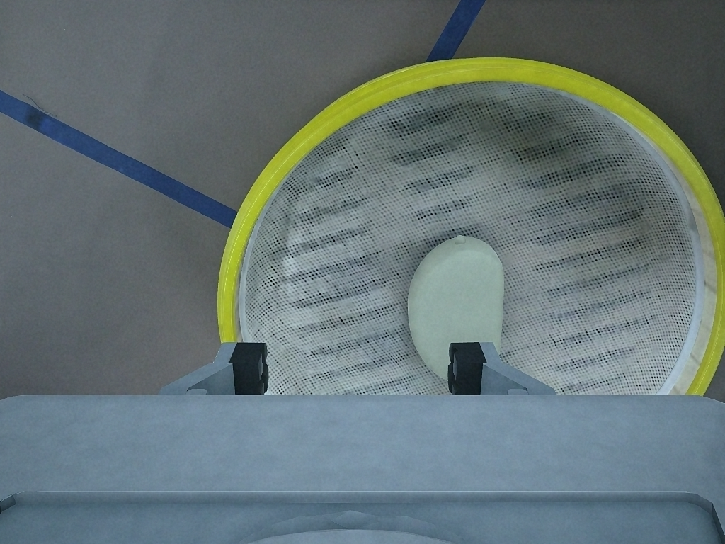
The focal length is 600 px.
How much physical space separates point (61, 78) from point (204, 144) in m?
0.073

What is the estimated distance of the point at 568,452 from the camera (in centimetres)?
13.6

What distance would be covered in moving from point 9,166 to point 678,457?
12.37 inches

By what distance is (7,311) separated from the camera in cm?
33.2

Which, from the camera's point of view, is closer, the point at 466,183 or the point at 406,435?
the point at 406,435

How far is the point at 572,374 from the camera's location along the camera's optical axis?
1.013 feet

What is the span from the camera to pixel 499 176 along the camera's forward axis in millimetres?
273

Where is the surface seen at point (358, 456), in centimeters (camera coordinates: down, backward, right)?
(4.1, -13.5, -0.1)

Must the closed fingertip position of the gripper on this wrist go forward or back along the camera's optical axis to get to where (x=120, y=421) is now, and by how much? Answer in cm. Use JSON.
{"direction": "back", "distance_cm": 6.5}

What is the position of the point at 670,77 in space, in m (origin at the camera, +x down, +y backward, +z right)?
(-0.091, -0.282, 0.144)

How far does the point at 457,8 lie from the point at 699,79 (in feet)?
0.390

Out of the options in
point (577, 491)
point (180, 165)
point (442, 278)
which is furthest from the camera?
point (180, 165)

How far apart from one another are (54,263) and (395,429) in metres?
0.251

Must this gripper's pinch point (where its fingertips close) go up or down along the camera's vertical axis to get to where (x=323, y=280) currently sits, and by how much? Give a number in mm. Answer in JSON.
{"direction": "up", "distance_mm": 26}

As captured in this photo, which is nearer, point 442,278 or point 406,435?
point 406,435

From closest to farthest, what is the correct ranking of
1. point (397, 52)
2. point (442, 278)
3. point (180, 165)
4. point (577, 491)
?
1. point (577, 491)
2. point (442, 278)
3. point (397, 52)
4. point (180, 165)

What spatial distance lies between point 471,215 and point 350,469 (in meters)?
0.173

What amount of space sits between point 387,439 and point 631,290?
0.199 metres

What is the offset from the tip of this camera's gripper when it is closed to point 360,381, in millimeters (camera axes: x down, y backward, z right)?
(26, -100, 1)

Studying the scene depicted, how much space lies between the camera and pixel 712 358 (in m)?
0.262

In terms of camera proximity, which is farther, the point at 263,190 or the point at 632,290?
the point at 632,290

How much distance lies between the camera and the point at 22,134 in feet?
0.976

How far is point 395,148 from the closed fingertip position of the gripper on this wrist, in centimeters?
10.4

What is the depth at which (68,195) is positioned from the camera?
0.308 m

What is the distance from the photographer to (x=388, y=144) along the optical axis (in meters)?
0.269

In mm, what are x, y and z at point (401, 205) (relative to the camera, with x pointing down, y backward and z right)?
(-31, -279, 18)

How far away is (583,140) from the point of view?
0.876 feet
